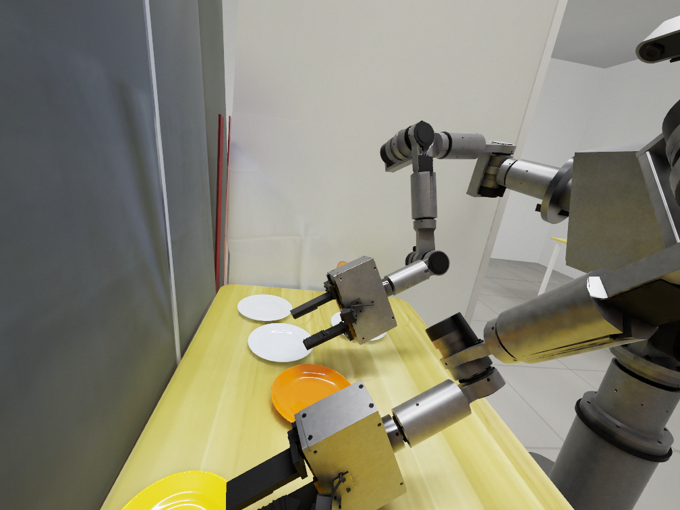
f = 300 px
In this picture, how far from the camera is the white plate at (282, 336)?
1: 38.4 in 2: 27.3 in

2

In this picture, how far from the camera is the spot at (357, 459)?
1: 12.6 in 2: 24.8 in

1

In this picture, how far from the camera is the spot at (612, 326)?
1: 8.6 in 2: 12.7 in

1

